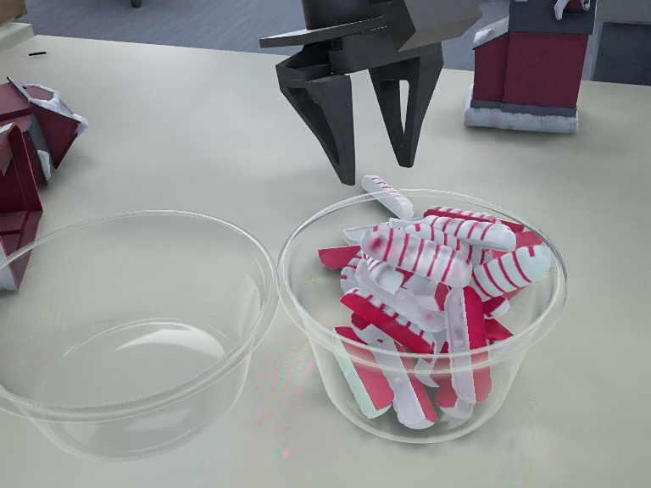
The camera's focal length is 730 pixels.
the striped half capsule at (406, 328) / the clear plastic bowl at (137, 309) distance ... 0.157 m
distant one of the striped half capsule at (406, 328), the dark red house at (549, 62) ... the dark red house
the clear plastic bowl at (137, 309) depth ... 0.409 m
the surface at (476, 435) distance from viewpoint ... 0.335 m
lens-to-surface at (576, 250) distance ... 0.448 m
